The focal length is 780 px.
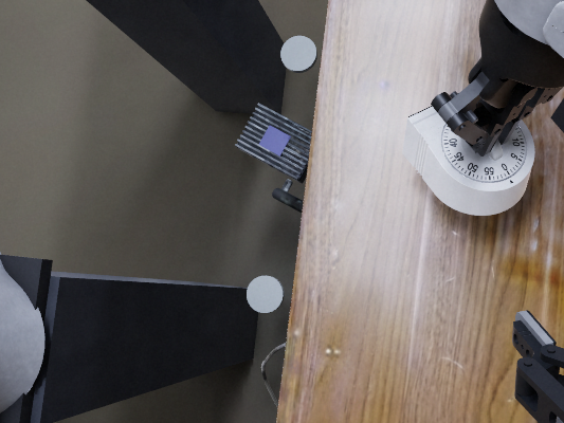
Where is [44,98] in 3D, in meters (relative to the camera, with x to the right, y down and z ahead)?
(-0.521, -0.248, 1.731)

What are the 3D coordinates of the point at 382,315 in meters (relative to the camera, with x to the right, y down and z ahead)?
(0.088, 0.091, 0.680)

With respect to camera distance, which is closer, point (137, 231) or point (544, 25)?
point (544, 25)

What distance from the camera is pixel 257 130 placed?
1.25 meters

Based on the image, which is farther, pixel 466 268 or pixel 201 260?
pixel 201 260

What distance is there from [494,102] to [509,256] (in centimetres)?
22.2

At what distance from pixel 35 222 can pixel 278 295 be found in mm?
708

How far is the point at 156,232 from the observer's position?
1646mm

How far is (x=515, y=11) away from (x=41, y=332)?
1.695 feet

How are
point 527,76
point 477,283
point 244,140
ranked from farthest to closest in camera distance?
point 244,140 > point 477,283 > point 527,76

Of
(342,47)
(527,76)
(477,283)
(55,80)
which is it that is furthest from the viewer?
(55,80)

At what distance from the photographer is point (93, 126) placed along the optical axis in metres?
1.70

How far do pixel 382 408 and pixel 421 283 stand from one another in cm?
11.3

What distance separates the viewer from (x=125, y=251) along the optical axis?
165.5 centimetres

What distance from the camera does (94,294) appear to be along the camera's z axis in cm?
82.3

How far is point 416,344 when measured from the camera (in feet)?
2.20

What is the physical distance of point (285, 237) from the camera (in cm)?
159.1

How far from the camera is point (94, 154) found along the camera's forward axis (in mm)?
1693

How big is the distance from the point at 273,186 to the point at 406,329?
95.4cm

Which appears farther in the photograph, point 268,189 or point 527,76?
point 268,189

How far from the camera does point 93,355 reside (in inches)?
32.83

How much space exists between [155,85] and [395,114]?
42.16 inches

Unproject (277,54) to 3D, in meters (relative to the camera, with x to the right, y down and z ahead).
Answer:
(-0.008, -0.310, 1.541)
